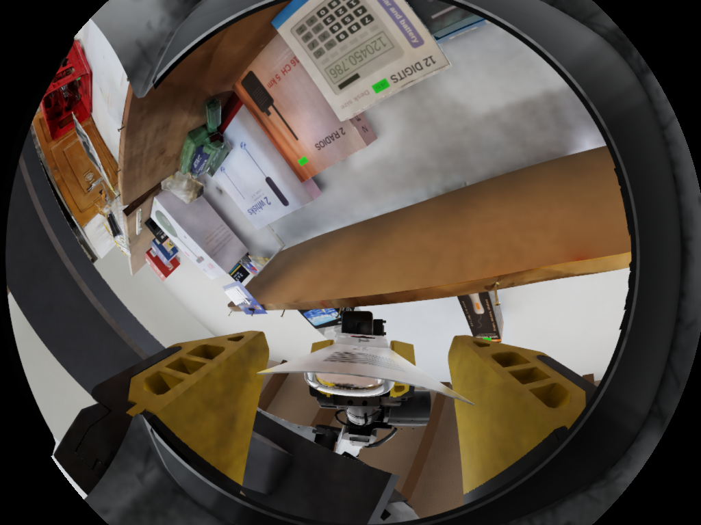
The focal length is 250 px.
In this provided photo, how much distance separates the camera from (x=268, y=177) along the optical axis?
49.7 cm

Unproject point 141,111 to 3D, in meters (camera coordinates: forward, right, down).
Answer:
(0.209, -0.294, -0.213)

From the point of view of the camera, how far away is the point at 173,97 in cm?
24.2

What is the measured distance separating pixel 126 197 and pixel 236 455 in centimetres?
62.9

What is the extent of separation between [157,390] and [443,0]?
90 mm

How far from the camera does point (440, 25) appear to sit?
170 millimetres

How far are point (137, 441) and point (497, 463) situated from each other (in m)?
0.080

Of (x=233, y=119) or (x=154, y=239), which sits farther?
(x=154, y=239)

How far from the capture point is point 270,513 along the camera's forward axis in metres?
0.009

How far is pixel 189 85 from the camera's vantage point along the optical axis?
0.245 metres

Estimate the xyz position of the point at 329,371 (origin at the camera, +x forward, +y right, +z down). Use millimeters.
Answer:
(52, -5, 25)

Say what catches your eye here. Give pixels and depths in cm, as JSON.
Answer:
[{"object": "metal straw", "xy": [367, 366], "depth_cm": 6.7}, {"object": "green box", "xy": [205, 154], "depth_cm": 44.7}, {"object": "white appliance box", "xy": [198, 226], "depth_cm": 66.0}, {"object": "white calculator box", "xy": [339, 40], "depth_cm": 21.6}]

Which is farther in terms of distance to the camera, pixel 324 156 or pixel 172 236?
pixel 172 236

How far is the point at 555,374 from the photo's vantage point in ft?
0.158

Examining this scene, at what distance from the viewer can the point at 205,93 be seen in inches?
11.80

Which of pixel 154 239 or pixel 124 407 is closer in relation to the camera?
pixel 124 407

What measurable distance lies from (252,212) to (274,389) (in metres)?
1.560

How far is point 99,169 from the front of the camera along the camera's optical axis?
322 mm
